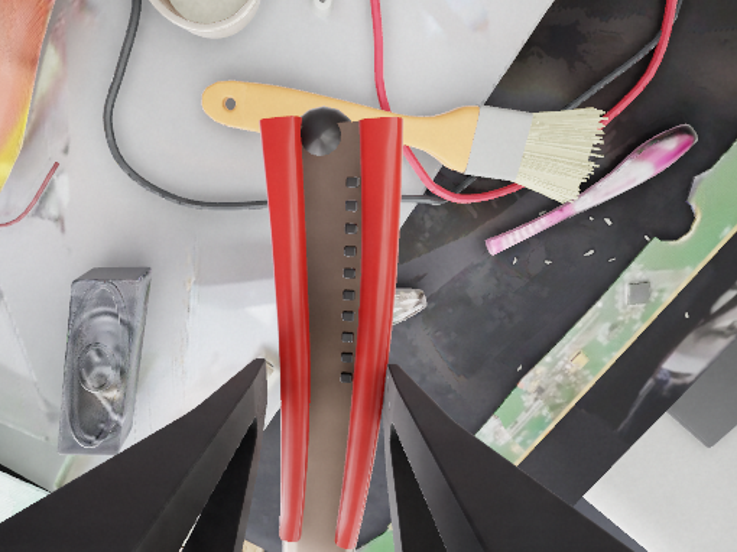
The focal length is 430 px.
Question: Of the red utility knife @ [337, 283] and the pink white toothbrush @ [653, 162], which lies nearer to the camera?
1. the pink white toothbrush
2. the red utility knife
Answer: 2. the red utility knife

